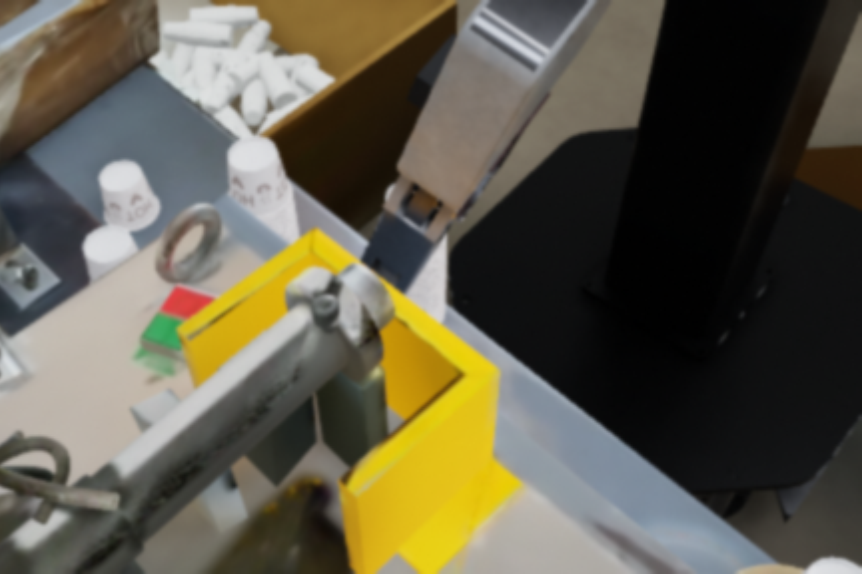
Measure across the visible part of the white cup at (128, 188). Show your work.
Actual span ≈ 5.8 cm
Opposite edges: (125, 161), (134, 231)
Span in the image = √((134 - 125)² + (231 - 161)²) = 71 px
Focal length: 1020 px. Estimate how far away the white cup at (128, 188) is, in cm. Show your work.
Depth = focal length × actual span / span in the image = 1020 × 5.8 / 71 = 83.3 cm
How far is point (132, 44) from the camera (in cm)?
95.9
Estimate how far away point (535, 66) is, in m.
0.429
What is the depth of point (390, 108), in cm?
160.5
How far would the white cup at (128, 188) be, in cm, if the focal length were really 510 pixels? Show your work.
Depth = focal length × actual span / span in the image = 510 × 5.8 / 71 = 41.7 cm
